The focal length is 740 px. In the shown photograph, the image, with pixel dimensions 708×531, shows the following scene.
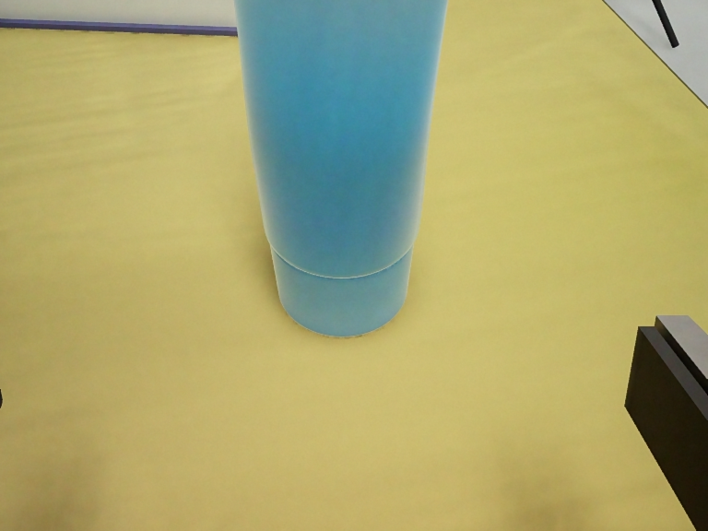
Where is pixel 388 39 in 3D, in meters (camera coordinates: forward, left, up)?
(0.110, -0.005, 0.033)

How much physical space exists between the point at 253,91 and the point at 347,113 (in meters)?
0.021

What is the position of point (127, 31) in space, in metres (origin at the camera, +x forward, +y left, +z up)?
(0.259, 0.079, 0.082)

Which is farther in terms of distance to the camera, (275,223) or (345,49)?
(275,223)

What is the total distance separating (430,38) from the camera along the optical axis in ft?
0.367

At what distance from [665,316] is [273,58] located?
7.2cm

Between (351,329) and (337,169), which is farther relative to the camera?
(351,329)

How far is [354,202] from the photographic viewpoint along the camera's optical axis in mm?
134

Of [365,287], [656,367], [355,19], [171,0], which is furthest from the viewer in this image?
[171,0]

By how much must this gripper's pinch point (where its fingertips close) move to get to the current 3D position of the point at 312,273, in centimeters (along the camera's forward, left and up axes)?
(5.5, 0.3, 1.1)

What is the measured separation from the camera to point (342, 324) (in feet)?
0.540

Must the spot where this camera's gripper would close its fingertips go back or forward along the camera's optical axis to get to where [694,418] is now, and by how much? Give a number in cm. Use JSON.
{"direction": "back", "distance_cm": 1.9}

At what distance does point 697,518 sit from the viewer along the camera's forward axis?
0.254 ft

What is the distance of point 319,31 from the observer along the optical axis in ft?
0.370

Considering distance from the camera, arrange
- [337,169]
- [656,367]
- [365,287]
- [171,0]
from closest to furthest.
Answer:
1. [656,367]
2. [337,169]
3. [365,287]
4. [171,0]

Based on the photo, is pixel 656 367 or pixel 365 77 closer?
pixel 656 367

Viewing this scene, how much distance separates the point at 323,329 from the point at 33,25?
0.171 m

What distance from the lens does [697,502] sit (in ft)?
0.254

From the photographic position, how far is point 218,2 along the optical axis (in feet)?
0.823

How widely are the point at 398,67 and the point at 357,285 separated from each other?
54 millimetres

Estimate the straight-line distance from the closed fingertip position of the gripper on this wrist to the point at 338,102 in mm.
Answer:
45

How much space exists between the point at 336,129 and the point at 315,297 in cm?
4.6

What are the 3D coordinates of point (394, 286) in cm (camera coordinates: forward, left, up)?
(16.2, -0.9, -0.5)

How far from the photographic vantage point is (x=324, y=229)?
5.54 inches

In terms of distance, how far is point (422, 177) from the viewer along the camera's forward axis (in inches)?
5.57

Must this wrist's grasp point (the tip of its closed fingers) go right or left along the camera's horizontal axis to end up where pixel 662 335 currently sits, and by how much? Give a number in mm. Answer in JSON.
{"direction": "right", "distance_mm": 44}
